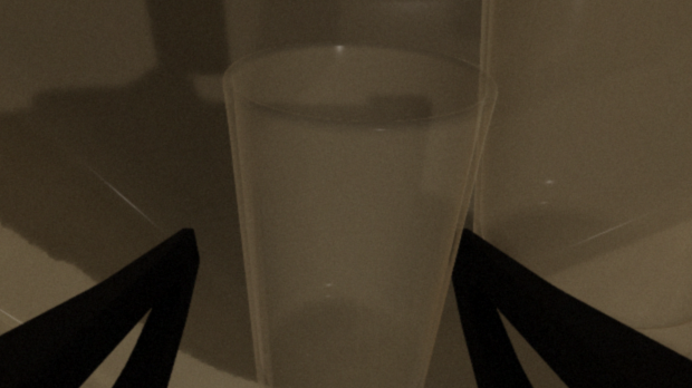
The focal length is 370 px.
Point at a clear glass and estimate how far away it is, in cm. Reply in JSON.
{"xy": [377, 270], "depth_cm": 7.8}
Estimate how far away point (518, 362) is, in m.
0.087
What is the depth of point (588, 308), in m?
0.066
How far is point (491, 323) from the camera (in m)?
0.092
